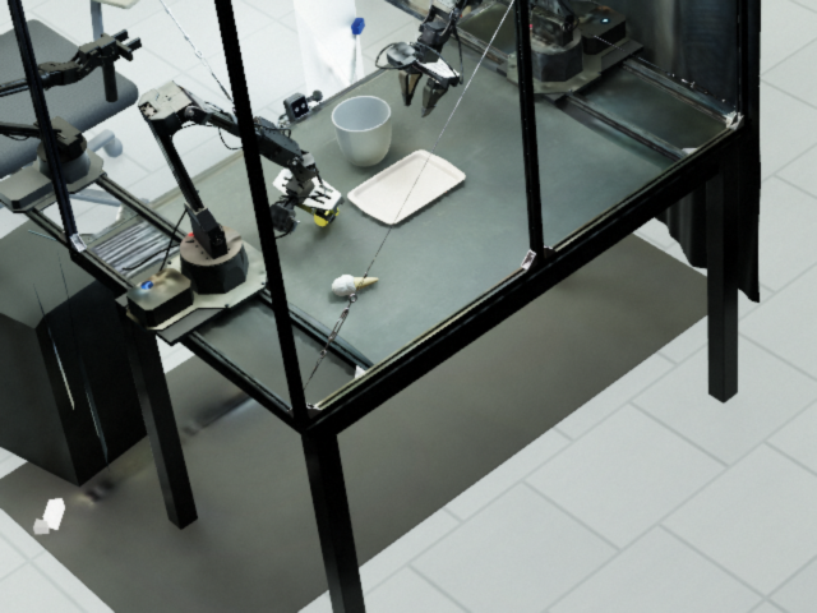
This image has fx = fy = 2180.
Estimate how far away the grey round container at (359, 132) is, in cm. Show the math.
Physical size ≈ 14.9 cm
Opposite edges: (361, 96), (361, 165)
Apparent size = 165 − 96 = 69 px
Distance = focal length × physical size ÷ apparent size = 2180 × 14.9 ÷ 69 = 470.8 cm
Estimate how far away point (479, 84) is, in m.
4.768
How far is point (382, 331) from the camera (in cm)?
419.2
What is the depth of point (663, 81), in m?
4.691
